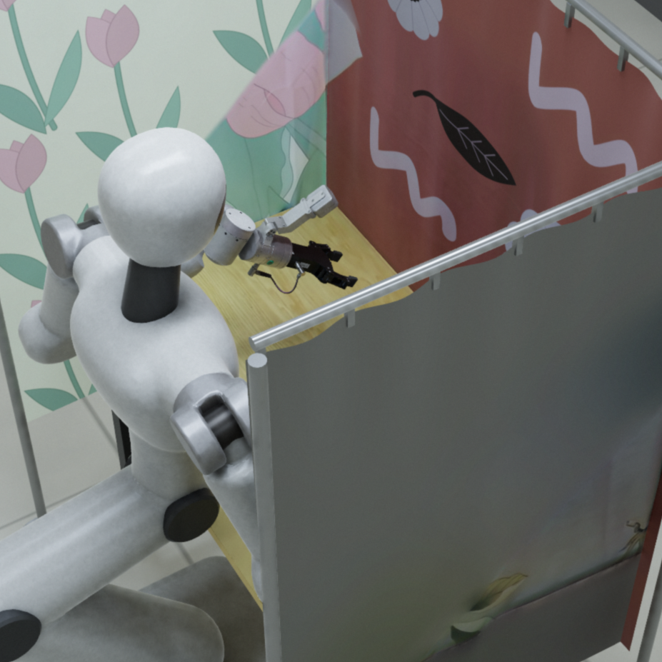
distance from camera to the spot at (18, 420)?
That's 10.8 feet.
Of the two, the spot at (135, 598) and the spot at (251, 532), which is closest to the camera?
The spot at (251, 532), it seems.
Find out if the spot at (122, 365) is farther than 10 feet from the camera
No.
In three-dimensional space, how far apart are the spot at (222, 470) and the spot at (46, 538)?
Around 1.5 feet, point to point.
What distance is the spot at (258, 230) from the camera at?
9.0 feet, roughly.
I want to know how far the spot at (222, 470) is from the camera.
7.3 feet, roughly.
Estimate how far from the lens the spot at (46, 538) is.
It's about 8.3 feet away.
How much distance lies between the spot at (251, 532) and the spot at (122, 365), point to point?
About 1.0 feet.
